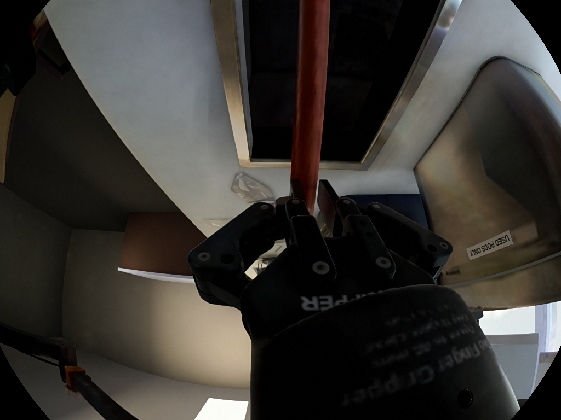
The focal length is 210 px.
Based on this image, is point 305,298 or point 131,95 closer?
point 305,298

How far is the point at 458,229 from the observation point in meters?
0.184

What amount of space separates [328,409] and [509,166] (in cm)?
21.3

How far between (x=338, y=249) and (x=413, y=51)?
189mm

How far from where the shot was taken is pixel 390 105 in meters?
0.187

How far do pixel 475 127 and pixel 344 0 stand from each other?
0.375 m

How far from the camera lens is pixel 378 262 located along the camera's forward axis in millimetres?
75

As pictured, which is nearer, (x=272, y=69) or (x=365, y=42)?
(x=365, y=42)

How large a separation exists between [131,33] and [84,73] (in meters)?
0.073

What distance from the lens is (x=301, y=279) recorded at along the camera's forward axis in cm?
7.6

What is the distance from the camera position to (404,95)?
16.7 cm

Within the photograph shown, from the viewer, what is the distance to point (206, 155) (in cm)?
26.3

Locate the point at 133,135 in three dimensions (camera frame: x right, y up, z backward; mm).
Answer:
(-180, 92, -210)

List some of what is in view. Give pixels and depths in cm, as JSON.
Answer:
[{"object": "reddish-brown stick", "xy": [314, 115], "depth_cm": 13.8}]

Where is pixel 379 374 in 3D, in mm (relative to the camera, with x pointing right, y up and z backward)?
(16, -27, -26)

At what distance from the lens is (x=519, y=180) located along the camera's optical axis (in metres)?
0.094

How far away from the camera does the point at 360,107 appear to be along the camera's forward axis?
41.3 centimetres

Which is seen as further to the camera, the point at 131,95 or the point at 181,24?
the point at 131,95
